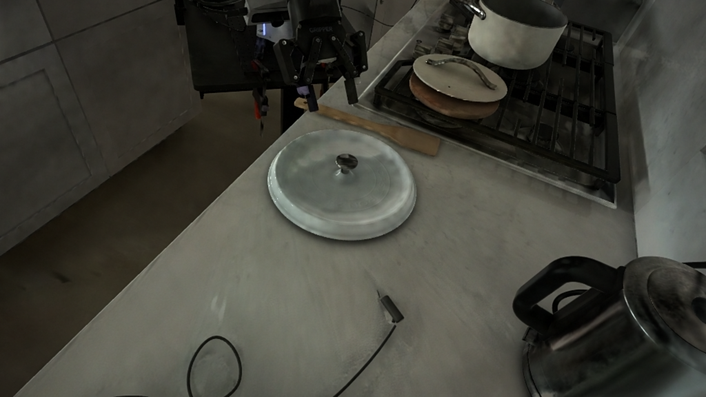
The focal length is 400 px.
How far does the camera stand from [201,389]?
0.418 meters

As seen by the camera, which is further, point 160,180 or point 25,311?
point 160,180

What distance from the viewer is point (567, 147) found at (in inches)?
33.35

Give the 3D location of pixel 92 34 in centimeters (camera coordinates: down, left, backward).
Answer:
(-55.5, 88.1, -134.1)

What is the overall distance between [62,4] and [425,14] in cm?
111.2

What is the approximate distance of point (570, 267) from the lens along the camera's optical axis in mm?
377

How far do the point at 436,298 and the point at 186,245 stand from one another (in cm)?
34.4

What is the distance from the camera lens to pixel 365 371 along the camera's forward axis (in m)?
0.455

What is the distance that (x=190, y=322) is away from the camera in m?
0.465

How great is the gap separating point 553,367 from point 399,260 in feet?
0.741

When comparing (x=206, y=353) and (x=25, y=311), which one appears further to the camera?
(x=25, y=311)

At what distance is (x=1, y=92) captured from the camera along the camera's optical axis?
3.825ft

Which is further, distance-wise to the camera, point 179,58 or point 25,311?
point 179,58

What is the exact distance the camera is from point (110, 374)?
0.415 metres

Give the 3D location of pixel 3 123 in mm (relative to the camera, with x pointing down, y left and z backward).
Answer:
(-227, 1062, -1206)

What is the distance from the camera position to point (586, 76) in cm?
109.9

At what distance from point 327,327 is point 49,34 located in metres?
1.334
